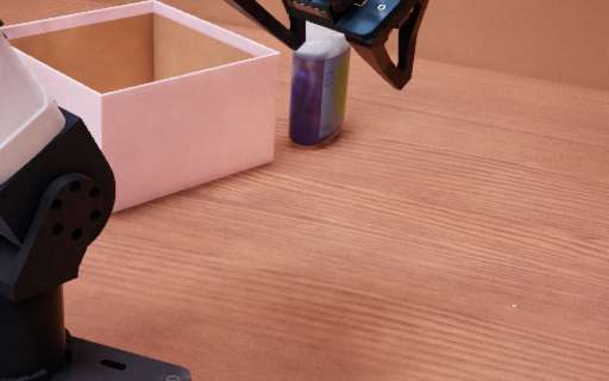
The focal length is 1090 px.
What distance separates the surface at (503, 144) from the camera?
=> 41.4 inches
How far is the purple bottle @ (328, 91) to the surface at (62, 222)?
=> 18.9 inches
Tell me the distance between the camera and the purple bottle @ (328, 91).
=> 39.2 inches
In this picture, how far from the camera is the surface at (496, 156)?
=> 40.3 inches
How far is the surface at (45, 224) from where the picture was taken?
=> 21.4 inches
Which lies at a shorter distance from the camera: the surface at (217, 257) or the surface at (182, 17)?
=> the surface at (217, 257)
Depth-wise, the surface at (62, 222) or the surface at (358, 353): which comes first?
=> the surface at (62, 222)
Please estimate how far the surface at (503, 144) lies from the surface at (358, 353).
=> 15.7 inches
